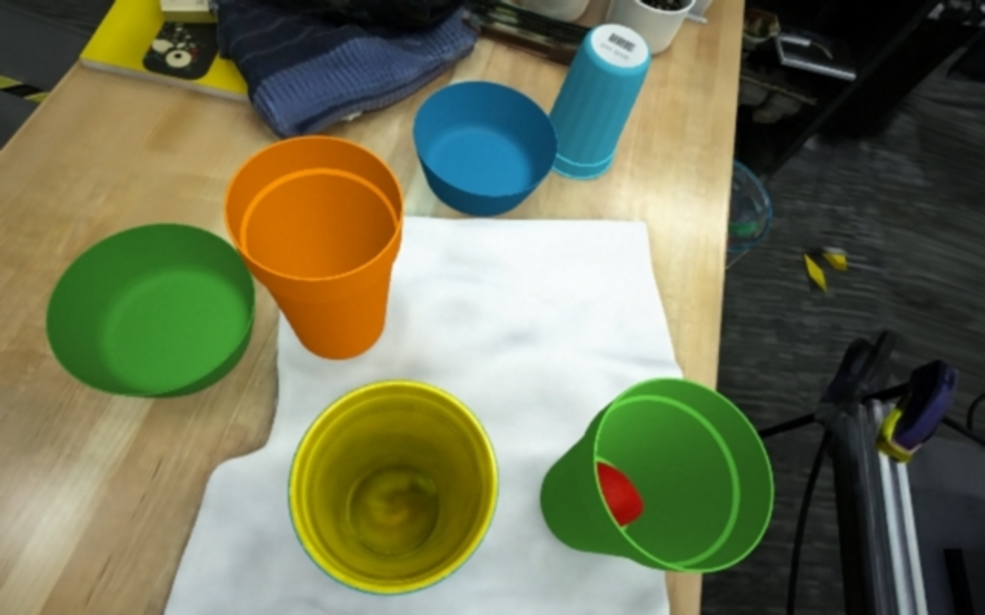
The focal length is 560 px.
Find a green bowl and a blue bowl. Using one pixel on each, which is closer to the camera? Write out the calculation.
Green bowl: pixel (117, 291), depth ≈ 39.2 cm
Blue bowl: pixel (507, 136), depth ≈ 51.3 cm
Depths: 39.2 < 51.3
Answer: green bowl
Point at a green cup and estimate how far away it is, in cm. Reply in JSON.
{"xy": [708, 520], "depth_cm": 29.8}
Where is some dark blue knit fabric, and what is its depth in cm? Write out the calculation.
Location: (337, 80)
Edges: (324, 128), (343, 26)
Span in pixels = sqrt((343 - 324)^2 + (128 - 26)^2) = 104 px
True span ≈ 9.1 cm
Depth = focal length * true span / span in pixels = 560 * 9.1 / 104 = 49.0 cm
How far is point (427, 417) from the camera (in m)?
0.28
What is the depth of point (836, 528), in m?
1.49
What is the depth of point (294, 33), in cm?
49.7
